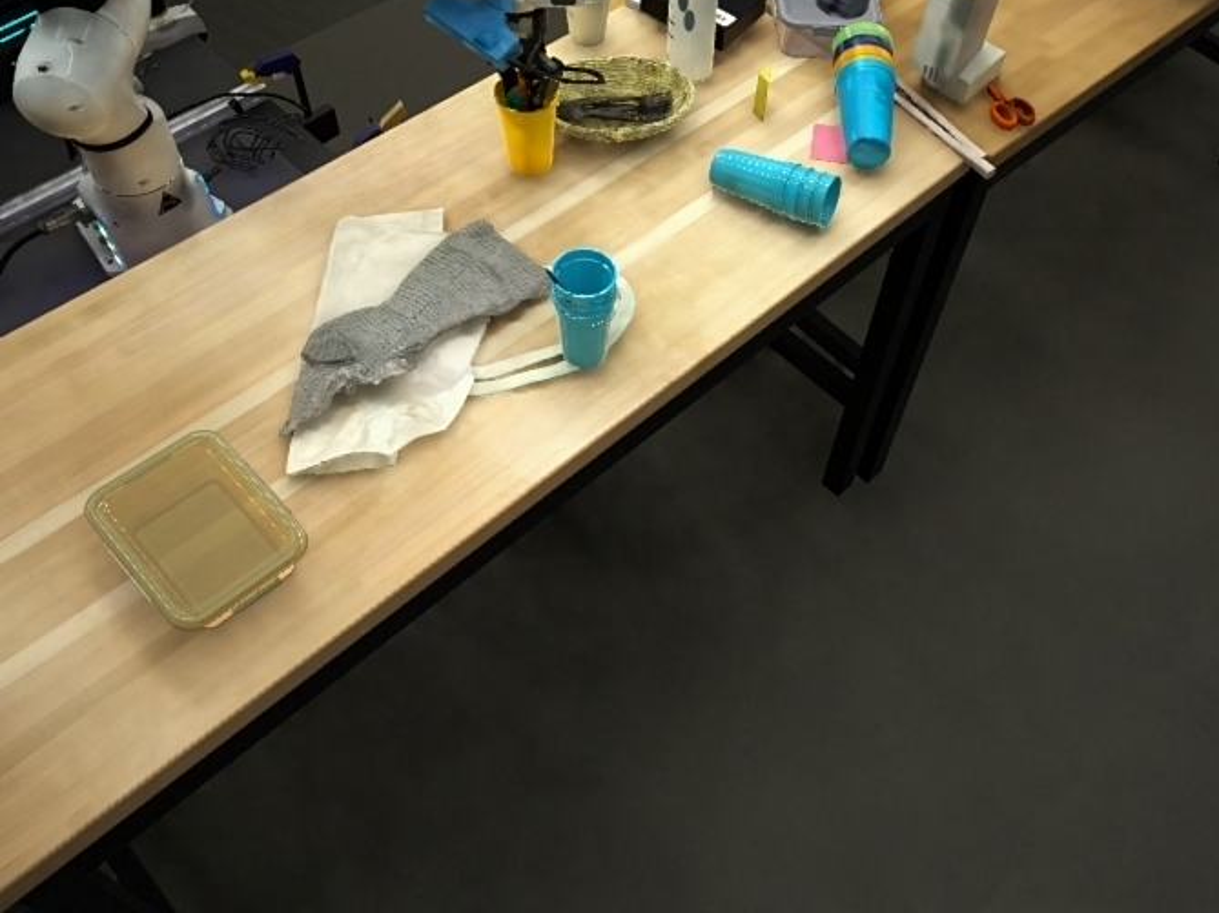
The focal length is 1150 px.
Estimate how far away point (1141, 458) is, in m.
2.584
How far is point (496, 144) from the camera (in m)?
1.652
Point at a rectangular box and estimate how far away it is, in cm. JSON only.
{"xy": [972, 4], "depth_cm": 159.4}
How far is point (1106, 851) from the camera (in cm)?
208.2
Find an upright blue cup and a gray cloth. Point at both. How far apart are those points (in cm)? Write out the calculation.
Upright blue cup: at (576, 272), depth ~ 136.2 cm
Gray cloth: at (440, 292), depth ~ 145.3 cm
Offset in the image plane ~ 18.3 cm
Depth offset = 145.3 - 136.2 = 9.1 cm
Distance = sqrt(offset in the image plane**2 + depth offset**2) = sqrt(18.3**2 + 9.1**2) = 20.4 cm
